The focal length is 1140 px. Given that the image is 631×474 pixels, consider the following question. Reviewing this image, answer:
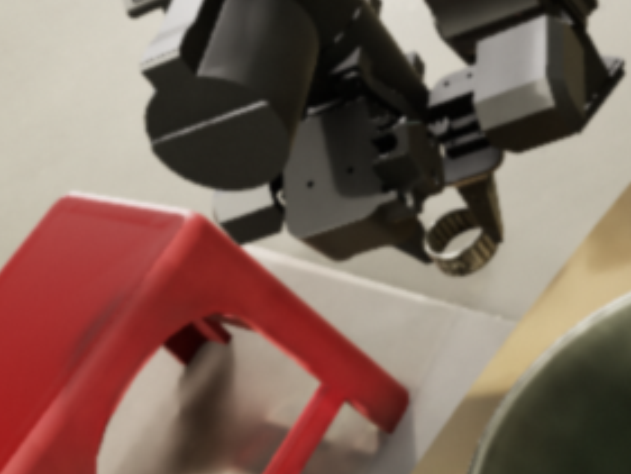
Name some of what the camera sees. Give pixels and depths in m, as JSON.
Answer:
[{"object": "red plastic stool", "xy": [50, 349], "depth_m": 0.830}]

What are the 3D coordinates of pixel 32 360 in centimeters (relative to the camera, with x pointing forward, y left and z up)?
(83.3, 20.9, -9.1)

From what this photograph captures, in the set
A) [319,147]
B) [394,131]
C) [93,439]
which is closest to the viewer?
[394,131]

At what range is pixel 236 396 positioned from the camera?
108.2cm

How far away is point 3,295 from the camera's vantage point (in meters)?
0.921

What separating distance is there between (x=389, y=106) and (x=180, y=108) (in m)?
0.111

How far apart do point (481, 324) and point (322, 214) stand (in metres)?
0.522

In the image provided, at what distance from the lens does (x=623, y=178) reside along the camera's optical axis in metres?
1.023

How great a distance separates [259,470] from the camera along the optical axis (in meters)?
1.003

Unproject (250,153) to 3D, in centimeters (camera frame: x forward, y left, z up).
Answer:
(42.8, 2.5, 3.1)

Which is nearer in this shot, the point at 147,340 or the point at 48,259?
the point at 147,340

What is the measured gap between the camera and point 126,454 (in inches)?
43.72

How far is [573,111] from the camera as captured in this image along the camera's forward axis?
1.603ft

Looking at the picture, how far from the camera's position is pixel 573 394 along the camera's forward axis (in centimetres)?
48.5

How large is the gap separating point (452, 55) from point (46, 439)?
70.5cm

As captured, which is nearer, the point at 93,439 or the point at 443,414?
the point at 93,439

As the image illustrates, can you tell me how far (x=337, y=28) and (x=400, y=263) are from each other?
63.5cm

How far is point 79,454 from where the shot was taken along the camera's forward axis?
2.575 feet
